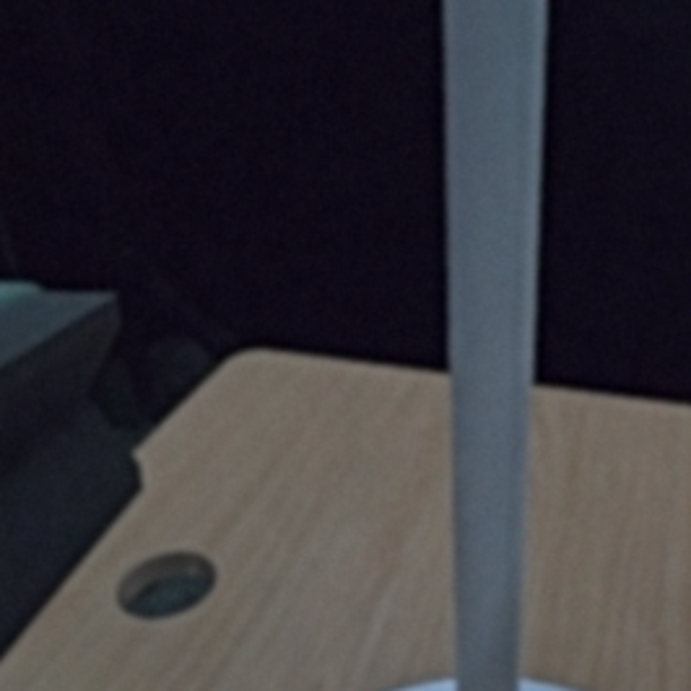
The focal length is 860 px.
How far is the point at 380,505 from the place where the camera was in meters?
0.516

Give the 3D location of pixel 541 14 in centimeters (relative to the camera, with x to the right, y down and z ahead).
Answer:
(3.7, -6.0, 15.6)

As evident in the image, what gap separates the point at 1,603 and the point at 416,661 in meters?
0.368

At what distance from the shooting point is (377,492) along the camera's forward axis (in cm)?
52.8

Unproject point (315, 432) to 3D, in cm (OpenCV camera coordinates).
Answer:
(-1.6, 6.0, 59.2)

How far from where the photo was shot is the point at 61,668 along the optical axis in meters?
0.432

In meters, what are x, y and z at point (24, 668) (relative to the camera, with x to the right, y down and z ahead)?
(-0.147, 0.154, 0.434)

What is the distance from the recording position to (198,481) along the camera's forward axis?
1.817 ft

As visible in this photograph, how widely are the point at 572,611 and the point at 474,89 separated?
337mm

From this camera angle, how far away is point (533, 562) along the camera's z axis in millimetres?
459

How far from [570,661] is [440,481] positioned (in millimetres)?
157

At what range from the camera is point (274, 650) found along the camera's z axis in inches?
16.76

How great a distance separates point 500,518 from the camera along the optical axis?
0.660 ft

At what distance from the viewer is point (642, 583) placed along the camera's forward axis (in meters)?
0.436

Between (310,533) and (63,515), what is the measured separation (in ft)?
1.406

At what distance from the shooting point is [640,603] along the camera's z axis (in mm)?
423
